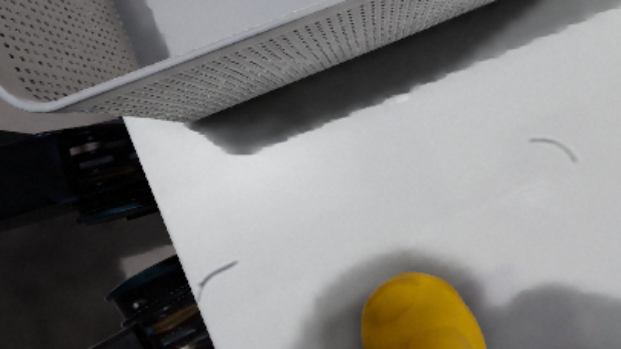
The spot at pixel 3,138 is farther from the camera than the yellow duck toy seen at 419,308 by 77.1 centimetres.
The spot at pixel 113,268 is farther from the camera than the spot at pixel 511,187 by 85.9 centimetres.
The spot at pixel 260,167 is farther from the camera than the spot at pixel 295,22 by 12.8 centimetres.
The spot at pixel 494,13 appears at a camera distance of 30.5 centimetres.
